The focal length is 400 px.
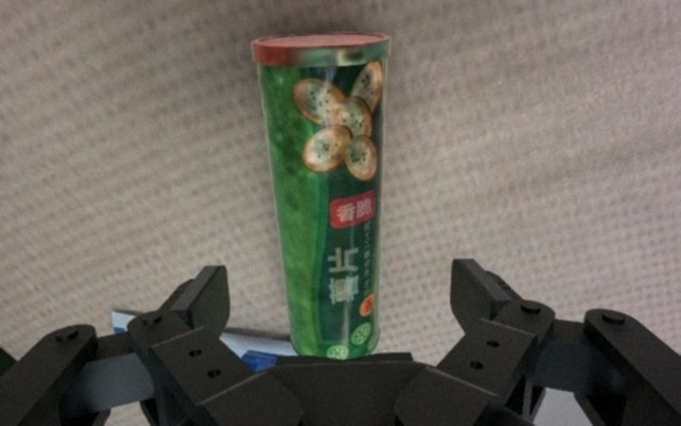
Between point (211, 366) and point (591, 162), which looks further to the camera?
point (591, 162)

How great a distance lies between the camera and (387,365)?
86mm

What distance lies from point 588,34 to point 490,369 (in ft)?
0.804

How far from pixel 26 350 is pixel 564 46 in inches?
18.97

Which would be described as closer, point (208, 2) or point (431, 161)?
point (208, 2)

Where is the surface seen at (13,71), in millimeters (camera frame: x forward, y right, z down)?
(238, -197, -85)

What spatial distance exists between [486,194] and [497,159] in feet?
0.089

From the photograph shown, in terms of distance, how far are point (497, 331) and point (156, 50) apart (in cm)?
24.0

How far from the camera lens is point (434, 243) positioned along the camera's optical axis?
12.07 inches

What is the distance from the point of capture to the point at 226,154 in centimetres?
26.7

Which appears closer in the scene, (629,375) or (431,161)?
(629,375)

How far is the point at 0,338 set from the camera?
340 mm

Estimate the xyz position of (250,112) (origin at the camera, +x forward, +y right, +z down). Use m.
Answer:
(0.254, -0.058, -0.065)

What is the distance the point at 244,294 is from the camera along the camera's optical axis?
325 millimetres

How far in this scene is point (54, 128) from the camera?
10.05 inches

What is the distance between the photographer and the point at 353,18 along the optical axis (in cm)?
23.0

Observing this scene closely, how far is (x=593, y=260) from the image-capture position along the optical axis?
31.9 centimetres
